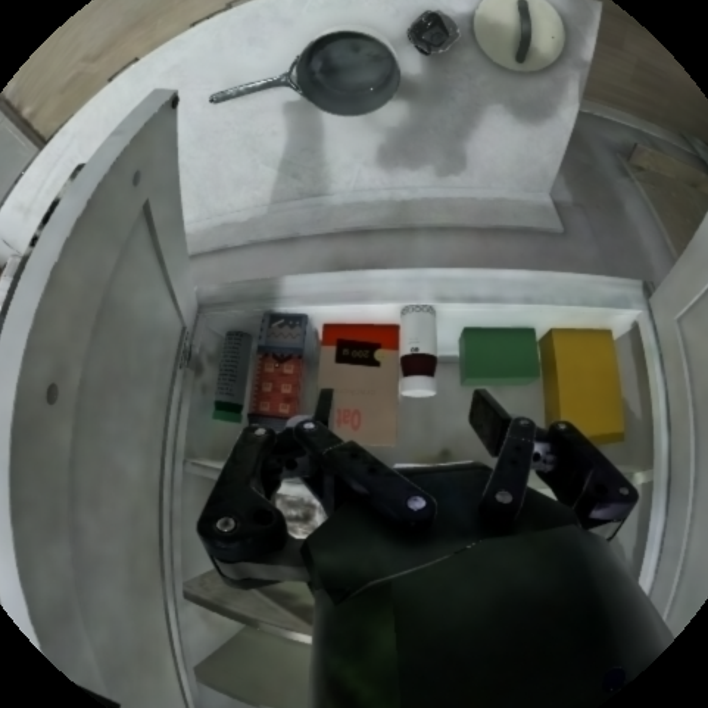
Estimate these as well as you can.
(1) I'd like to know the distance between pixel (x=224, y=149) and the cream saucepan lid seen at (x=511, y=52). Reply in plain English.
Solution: The distance separating pixel (x=224, y=149) and the cream saucepan lid seen at (x=511, y=52) is roughly 30.2 inches.
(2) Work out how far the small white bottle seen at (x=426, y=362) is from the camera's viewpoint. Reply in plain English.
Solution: Seen from the camera, the small white bottle seen at (x=426, y=362) lies at a depth of 14.0 inches.
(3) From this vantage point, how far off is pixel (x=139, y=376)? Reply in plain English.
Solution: Judging by eye, pixel (x=139, y=376) is 9.0 inches from the camera.
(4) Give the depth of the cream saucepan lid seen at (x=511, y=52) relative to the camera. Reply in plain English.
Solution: The scene depth at the cream saucepan lid seen at (x=511, y=52) is 12.7 inches.
